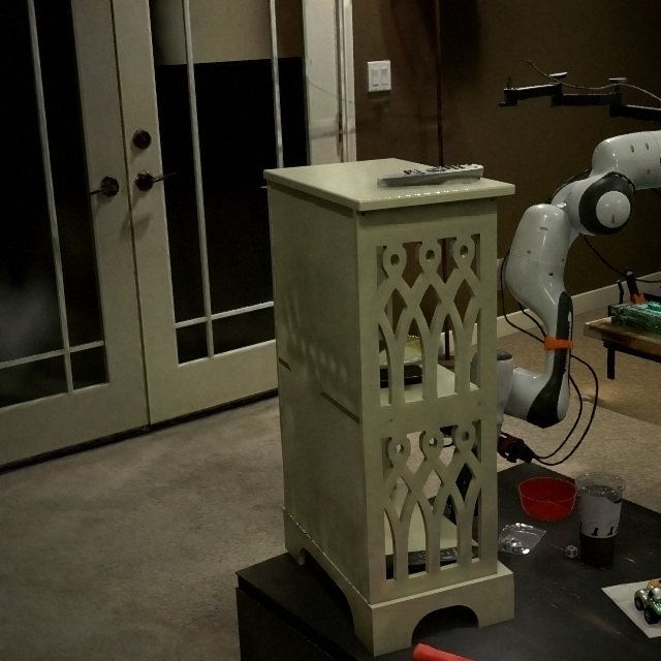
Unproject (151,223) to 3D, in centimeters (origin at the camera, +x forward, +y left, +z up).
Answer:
(363.1, 60.4, 36.0)

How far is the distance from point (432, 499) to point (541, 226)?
0.632 m

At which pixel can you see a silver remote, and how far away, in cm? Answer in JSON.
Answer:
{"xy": [457, 171], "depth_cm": 162.6}

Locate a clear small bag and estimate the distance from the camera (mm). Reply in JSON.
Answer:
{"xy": [521, 538], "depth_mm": 2058}

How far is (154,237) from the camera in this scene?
3.649m

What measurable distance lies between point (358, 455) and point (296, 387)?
26.7 cm

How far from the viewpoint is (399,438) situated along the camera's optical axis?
166.2cm

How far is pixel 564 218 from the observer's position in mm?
2060

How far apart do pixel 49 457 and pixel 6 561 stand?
0.693 metres

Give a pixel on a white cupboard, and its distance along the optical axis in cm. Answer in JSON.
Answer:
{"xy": [329, 420], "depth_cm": 177.2}

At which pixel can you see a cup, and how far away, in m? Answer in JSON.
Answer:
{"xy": [597, 549], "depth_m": 1.969}

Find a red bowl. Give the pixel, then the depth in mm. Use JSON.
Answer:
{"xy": [539, 503], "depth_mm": 2148}

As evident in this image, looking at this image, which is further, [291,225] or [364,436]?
[291,225]

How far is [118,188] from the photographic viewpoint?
3.525 m

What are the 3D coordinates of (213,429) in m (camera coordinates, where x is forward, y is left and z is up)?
(3.791, 0.412, -0.347)

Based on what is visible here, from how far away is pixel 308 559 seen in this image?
6.740 ft

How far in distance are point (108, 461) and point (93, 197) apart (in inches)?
33.96

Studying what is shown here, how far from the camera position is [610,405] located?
391.0cm

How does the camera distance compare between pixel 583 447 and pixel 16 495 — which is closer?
pixel 16 495

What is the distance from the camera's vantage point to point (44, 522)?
10.259 ft

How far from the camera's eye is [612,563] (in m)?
1.996

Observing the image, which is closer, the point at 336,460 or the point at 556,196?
the point at 336,460
